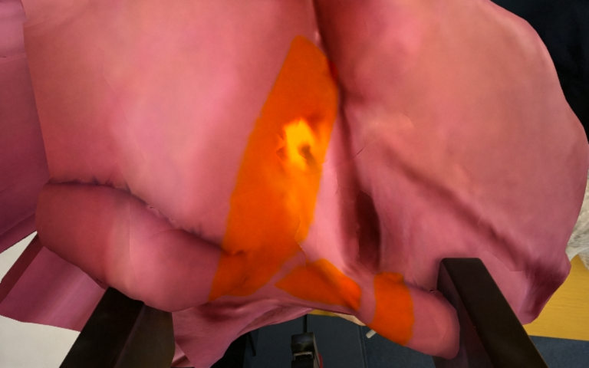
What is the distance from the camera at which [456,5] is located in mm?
86

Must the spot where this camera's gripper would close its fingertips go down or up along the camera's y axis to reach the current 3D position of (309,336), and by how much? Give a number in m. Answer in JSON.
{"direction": "down", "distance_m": 0.127}

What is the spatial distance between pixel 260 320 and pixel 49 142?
0.320ft

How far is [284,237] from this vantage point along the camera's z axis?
0.10 meters

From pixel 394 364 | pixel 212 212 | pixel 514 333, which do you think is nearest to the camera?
pixel 514 333

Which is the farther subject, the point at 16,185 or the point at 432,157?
the point at 16,185

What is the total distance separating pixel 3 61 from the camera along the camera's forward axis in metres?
0.12

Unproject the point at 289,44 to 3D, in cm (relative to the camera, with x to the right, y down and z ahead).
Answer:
(-0.1, -2.8, 10.0)

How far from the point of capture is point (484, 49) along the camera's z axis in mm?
86

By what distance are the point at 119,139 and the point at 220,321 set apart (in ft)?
0.18

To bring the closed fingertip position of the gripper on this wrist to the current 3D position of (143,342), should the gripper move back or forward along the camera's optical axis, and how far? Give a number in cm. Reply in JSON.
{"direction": "back", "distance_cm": 2.0}

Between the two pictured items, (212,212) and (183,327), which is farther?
(183,327)

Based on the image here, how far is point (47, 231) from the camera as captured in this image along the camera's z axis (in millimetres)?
79

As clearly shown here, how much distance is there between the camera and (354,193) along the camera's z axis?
0.09 metres

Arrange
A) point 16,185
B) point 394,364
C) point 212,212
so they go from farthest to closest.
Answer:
point 394,364 → point 16,185 → point 212,212

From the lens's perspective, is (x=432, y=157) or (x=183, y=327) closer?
(x=432, y=157)

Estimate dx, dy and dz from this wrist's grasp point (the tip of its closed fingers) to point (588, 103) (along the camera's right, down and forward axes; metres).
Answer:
(0.211, -0.080, 0.267)

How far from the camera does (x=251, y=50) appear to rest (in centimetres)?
9.7

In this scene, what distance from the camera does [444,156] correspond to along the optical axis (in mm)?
94

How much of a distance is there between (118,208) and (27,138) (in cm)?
6.2

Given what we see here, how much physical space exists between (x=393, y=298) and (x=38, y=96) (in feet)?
0.24

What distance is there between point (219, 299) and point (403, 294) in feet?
0.15

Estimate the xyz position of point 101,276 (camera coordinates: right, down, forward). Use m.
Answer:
(-0.029, 0.014, 0.077)

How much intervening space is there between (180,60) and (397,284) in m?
0.06

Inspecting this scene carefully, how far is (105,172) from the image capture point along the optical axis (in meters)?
0.09

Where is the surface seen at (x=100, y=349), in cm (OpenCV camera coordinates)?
(-2.6, 2.2, 6.9)

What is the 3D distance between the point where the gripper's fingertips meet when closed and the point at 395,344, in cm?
146.7
